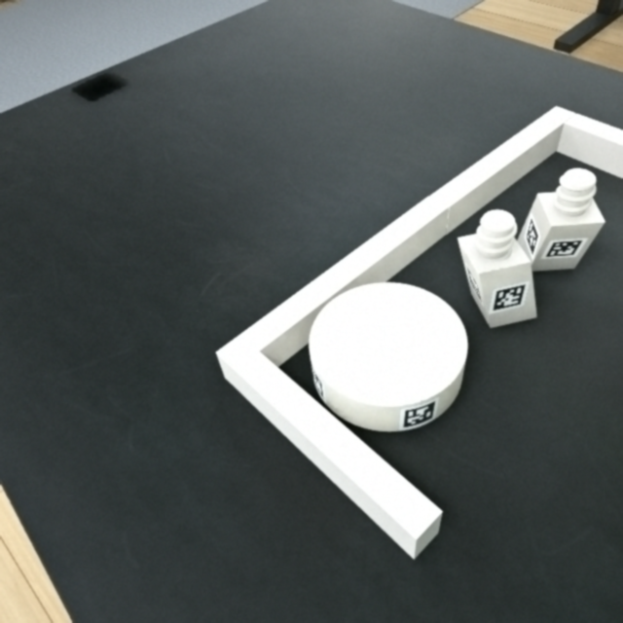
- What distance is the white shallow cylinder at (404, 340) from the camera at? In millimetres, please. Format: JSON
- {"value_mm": 362}
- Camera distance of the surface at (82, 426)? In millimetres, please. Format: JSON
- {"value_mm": 378}
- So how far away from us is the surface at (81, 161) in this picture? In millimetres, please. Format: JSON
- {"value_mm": 591}
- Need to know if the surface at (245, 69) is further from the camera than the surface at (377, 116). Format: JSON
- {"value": true}
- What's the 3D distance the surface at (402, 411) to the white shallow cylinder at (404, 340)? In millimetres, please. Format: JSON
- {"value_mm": 48}
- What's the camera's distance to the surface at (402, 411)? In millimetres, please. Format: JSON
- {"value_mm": 337}
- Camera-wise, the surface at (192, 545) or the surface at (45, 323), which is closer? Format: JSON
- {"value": "surface at (192, 545)"}
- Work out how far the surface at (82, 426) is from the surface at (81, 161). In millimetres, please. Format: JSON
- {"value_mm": 325}
